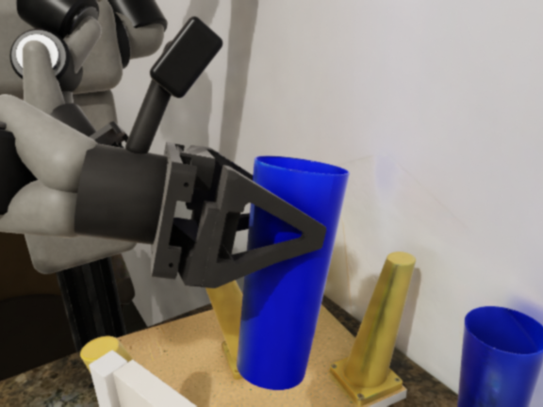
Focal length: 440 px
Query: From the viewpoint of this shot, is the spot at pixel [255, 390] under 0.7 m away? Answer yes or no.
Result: Yes
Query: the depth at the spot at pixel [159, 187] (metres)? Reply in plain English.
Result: The depth of the spot at pixel [159, 187] is 0.248 m.
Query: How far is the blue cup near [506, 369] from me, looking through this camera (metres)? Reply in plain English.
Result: Seen from the camera, the blue cup near [506, 369] lies at a depth of 0.350 m.
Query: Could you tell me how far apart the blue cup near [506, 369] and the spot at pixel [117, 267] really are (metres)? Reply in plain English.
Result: The blue cup near [506, 369] and the spot at pixel [117, 267] sit about 1.096 m from each other.
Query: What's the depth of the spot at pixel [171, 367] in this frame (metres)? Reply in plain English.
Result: The spot at pixel [171, 367] lies at roughly 0.537 m from the camera.
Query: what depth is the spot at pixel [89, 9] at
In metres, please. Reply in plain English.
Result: Measured from the camera, the spot at pixel [89, 9] is 0.452 m away.
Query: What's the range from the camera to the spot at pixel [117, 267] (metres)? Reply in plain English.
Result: From where the picture was taken, the spot at pixel [117, 267] is about 1.245 m away.
